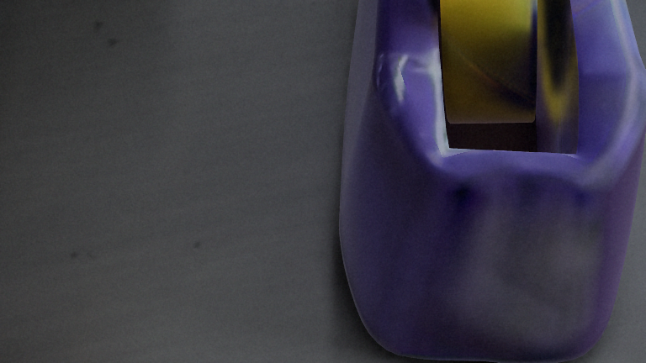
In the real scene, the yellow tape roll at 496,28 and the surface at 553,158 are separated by 4.2 cm, point to point.
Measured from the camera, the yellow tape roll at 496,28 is 33.5 cm away.
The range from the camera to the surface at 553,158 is 30.9 cm.
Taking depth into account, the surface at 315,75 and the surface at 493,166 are 14.7 cm apart.
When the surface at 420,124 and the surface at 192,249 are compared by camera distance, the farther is the surface at 192,249.
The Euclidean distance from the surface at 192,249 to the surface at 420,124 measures 12.4 cm.
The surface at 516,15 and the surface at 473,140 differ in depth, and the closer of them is the surface at 516,15.
